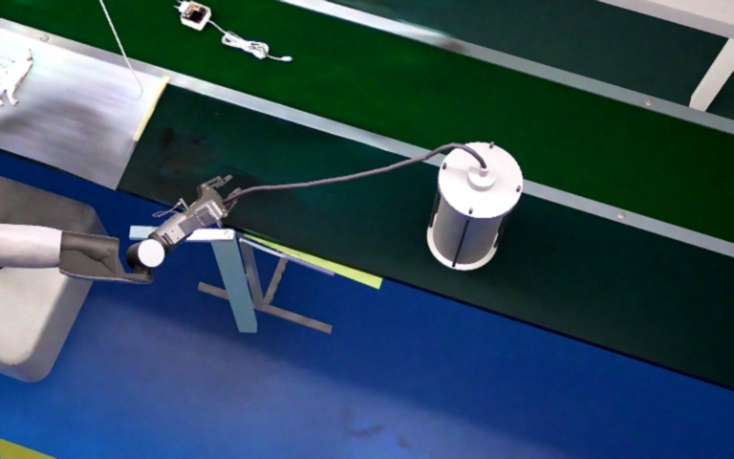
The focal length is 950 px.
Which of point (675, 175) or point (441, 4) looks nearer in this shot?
point (675, 175)

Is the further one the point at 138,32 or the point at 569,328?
the point at 138,32

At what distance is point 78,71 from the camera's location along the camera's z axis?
2410 millimetres

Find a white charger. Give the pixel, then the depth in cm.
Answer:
(190, 13), 247.5 cm

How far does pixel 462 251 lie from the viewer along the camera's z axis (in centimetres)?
215.2

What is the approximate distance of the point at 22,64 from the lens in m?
2.40

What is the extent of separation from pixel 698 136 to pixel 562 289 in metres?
0.56

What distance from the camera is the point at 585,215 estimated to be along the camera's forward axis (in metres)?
2.29

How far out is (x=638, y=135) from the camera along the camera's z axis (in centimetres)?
239.1

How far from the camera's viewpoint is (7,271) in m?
2.69

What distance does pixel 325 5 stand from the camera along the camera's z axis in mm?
2512

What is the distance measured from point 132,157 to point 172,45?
33.7 centimetres

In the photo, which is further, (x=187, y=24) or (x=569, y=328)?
(x=187, y=24)

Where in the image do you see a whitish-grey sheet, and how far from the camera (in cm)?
(68, 98), 237.8 cm

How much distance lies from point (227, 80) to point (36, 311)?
86.5 cm

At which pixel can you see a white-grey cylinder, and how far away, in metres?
[463,235], 2.046 metres

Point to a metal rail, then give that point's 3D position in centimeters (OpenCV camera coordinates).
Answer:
(158, 71), at (-53.3, -40.4, 241.6)

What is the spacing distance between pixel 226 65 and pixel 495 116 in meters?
0.70

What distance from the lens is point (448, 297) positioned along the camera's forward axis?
87.10 inches

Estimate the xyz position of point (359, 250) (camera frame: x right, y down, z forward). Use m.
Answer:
(-0.017, 0.049, 2.240)

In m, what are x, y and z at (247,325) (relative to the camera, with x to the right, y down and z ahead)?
(-0.362, 0.290, 2.856)
